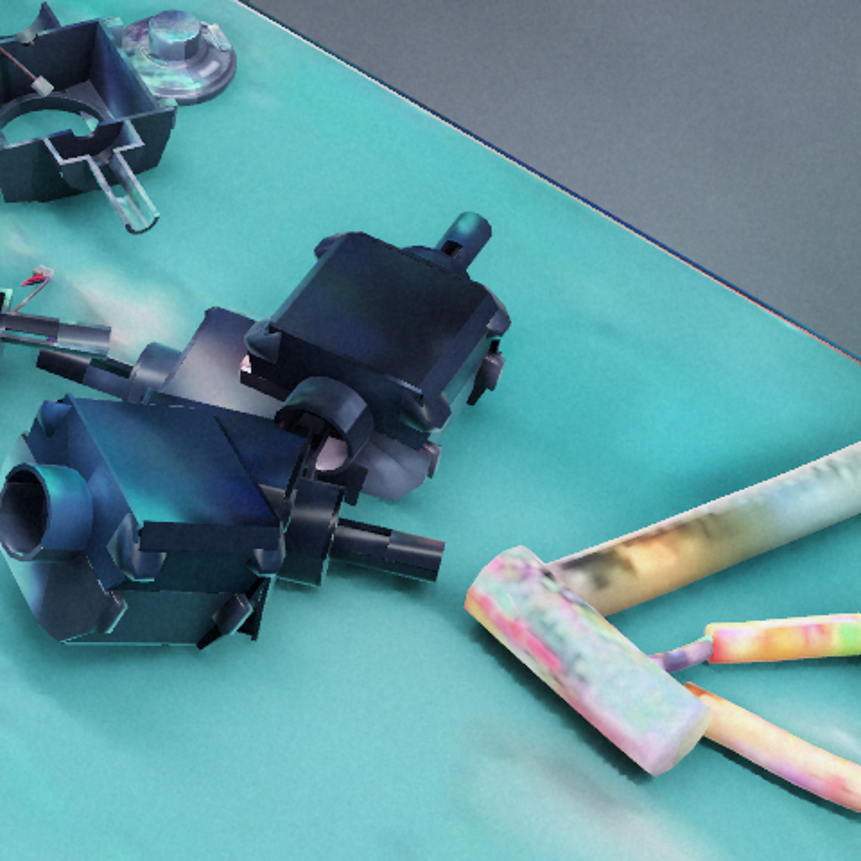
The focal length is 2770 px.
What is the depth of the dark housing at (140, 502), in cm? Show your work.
True span ≈ 7.2 cm
Edges: (133, 643), (145, 403)
Apparent span = √((145 − 133)² + (643 − 403)²) = 240 px
Depth = focal length × true span / apparent span = 2770 × 7.2 / 240 = 83.1 cm
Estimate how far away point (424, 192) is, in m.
1.004
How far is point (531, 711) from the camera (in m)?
0.847
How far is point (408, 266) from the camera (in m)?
0.896
